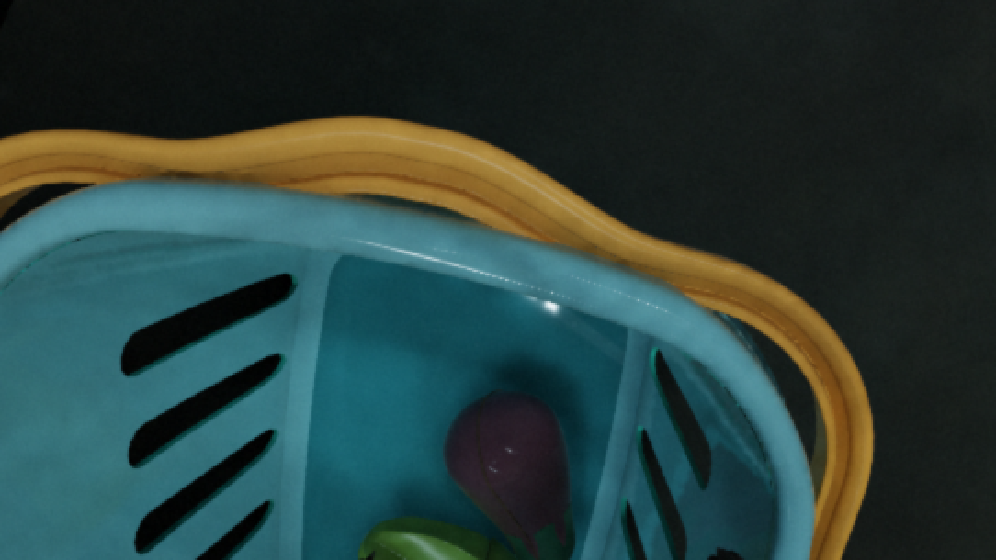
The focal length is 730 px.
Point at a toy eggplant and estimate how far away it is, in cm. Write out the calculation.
Position in the image: (517, 443)
Edges: (485, 514), (567, 446)
Span in pixels = sqrt((567 - 485)**2 + (514 - 446)**2) = 107 px
Physical span ~ 3.7 cm
Depth = focal length * physical span / span in pixels = 730 * 3.7 / 107 = 25.2 cm
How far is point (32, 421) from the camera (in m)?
0.16
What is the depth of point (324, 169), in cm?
13.5
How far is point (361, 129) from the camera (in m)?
0.13
